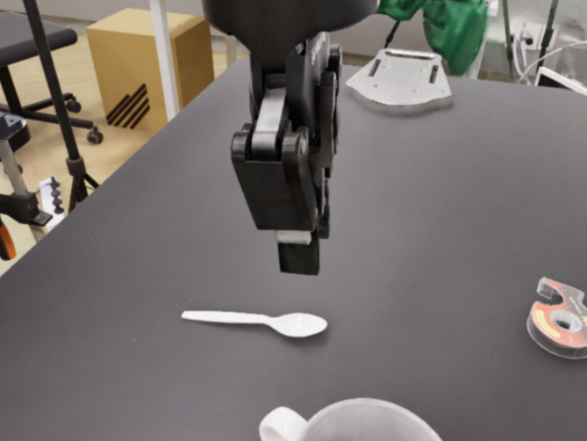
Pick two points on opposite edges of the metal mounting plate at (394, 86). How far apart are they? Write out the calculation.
Real span ≈ 18.9 cm
Edges: (345, 81), (448, 81)
Span in pixels = 448 - 345 = 103 px
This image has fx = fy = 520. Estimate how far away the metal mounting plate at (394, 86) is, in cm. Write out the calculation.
Depth = focal length × real span / span in pixels = 520 × 18.9 / 103 = 95.4 cm
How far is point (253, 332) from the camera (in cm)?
51.1
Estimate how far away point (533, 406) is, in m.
0.448
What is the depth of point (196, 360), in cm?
48.3
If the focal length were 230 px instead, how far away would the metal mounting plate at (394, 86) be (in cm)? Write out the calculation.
Depth = focal length × real span / span in pixels = 230 × 18.9 / 103 = 42.2 cm
